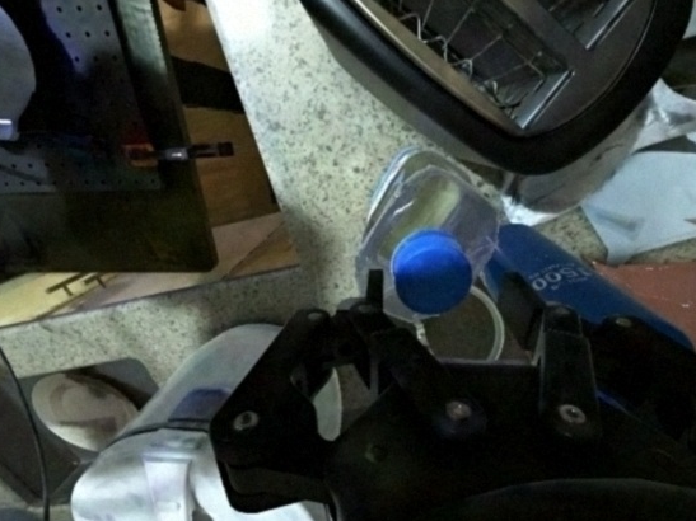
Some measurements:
Is the gripper going to be short of the spot at [631, 203] even after moving 20 in in the direction it points? (yes/no)
No
Before grasping the spot at [355, 111], what lateral and vertical alignment move is needed (inches)? A rough figure will do.
2 in to the left and 3 in up in the gripper's own frame.
How far do I shift left or right to line up with the spot at [631, 203] (inches)? A rough figure will do.
11 in to the right or so.
How much do I need to move up or down, in my own frame, to center the gripper on the spot at [630, 24] (inches)? A rough figure will do.
You need 5 in up.
